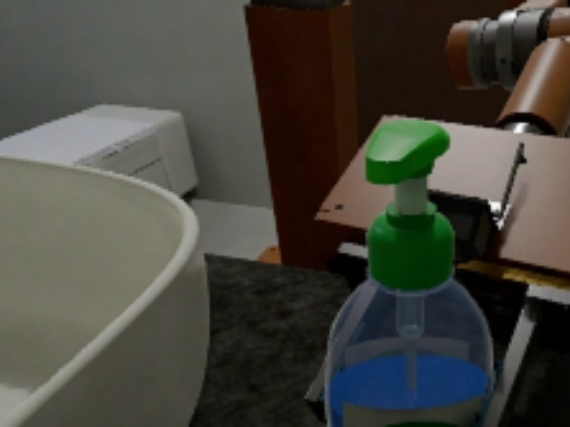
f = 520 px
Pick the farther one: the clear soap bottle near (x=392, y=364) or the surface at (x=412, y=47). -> The surface at (x=412, y=47)
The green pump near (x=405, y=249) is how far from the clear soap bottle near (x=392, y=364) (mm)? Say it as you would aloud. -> Forty-two millimetres
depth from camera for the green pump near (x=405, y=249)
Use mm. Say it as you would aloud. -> One hundred fifty-seven millimetres
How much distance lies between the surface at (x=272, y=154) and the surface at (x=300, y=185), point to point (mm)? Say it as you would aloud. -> Seventy-one millimetres
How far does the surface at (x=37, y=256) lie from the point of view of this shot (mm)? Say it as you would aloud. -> Three hundred eighty millimetres
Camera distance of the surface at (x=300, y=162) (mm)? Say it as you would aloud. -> Nine hundred ninety-six millimetres
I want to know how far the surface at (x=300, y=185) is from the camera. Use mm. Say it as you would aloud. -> One thousand seventeen millimetres
